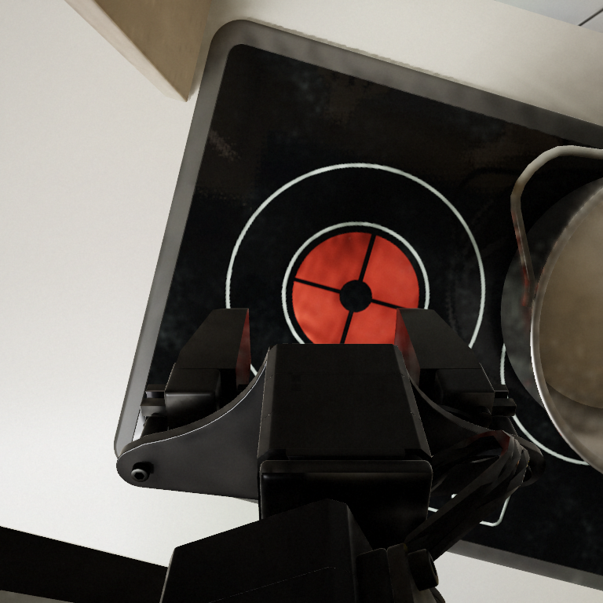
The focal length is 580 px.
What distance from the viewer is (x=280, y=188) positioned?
0.237 metres

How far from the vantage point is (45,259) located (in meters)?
0.244

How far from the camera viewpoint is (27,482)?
25.7 centimetres

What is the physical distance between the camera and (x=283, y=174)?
0.236 metres

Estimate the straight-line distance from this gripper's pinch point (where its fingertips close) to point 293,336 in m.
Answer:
0.048

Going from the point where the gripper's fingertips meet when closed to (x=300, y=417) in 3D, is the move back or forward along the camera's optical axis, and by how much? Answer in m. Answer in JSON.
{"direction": "back", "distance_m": 0.098}

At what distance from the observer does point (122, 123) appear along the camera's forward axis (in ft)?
0.775

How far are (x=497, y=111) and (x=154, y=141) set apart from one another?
0.140 meters

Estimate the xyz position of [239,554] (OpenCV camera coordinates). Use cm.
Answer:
(-0.8, 3.4, 7.9)

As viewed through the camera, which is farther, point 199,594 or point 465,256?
point 465,256

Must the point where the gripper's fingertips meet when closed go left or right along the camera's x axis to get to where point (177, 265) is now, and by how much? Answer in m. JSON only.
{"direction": "left", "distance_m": 0.059}

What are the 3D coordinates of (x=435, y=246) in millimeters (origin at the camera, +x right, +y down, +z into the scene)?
(56, -23, 241)

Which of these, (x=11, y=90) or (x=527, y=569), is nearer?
(x=11, y=90)

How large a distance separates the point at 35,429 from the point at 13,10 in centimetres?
17.3

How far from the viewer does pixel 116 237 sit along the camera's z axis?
0.243 m

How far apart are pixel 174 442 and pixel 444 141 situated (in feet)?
0.541

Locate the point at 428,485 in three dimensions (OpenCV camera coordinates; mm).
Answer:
(20, 29, 91)

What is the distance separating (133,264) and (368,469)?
17.9 cm

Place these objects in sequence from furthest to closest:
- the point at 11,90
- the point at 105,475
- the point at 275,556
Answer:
the point at 105,475 → the point at 11,90 → the point at 275,556

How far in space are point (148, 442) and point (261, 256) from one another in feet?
0.390

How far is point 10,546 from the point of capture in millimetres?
859

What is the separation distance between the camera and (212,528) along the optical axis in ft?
0.859

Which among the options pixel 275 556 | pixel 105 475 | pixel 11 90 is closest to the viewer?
pixel 275 556

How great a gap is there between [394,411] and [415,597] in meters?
0.037

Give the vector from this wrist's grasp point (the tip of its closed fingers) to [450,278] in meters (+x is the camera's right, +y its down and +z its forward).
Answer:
(0.055, -0.020, 0.045)

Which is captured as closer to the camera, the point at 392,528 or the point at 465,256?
the point at 392,528

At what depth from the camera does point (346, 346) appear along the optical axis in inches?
4.76
